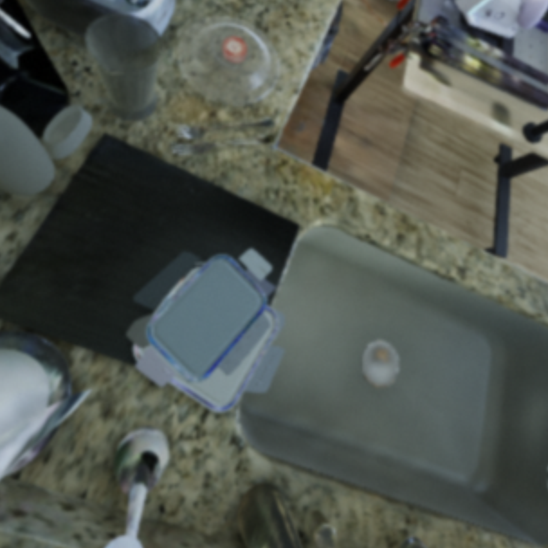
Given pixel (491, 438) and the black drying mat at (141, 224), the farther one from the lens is pixel (491, 438).
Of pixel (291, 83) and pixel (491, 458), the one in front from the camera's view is pixel (291, 83).
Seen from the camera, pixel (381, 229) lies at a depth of 0.783 meters.
